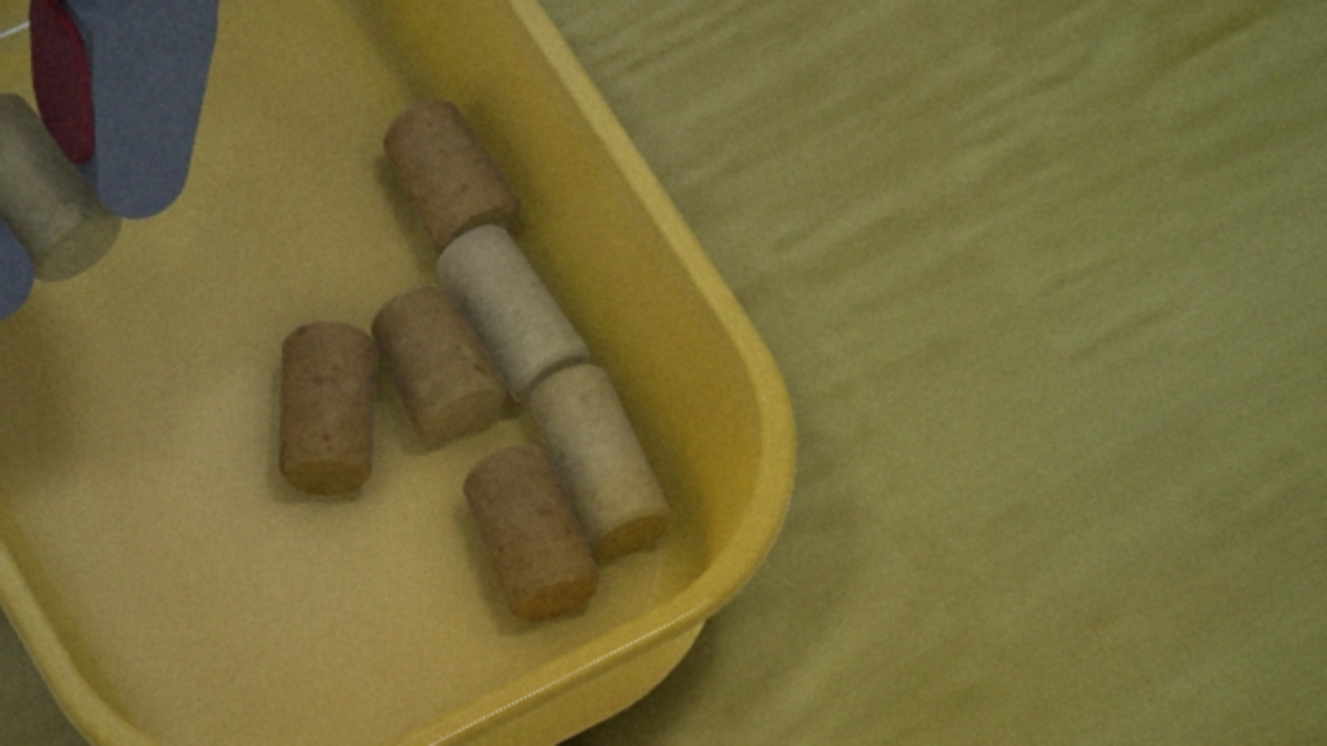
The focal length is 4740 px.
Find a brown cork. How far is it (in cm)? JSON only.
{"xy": [320, 371], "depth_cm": 104.0}
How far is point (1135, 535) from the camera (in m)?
1.061
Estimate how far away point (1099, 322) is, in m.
1.086
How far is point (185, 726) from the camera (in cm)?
102.1
